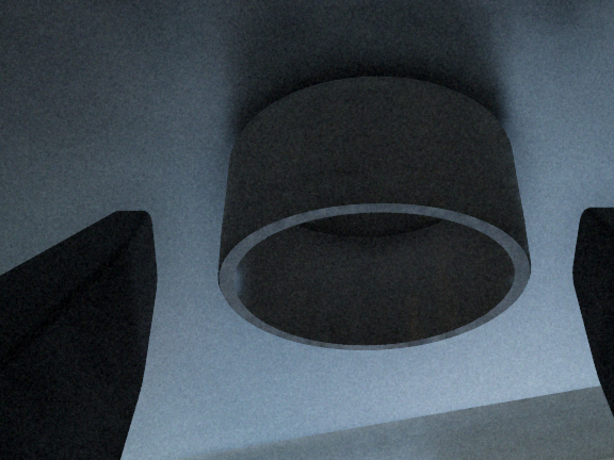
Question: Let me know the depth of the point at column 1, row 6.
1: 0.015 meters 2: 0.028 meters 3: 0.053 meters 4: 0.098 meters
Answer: 4

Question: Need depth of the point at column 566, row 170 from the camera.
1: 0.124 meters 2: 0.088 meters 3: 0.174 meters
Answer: 1

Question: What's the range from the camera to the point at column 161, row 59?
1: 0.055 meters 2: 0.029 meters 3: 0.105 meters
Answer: 3

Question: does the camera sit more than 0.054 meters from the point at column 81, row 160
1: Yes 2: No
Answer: 1

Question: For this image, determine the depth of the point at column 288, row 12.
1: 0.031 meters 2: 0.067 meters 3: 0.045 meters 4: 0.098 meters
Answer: 4

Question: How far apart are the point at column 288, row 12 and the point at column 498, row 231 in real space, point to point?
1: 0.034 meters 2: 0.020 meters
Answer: 1

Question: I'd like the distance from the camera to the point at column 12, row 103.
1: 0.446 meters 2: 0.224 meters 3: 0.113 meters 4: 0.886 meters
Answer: 3

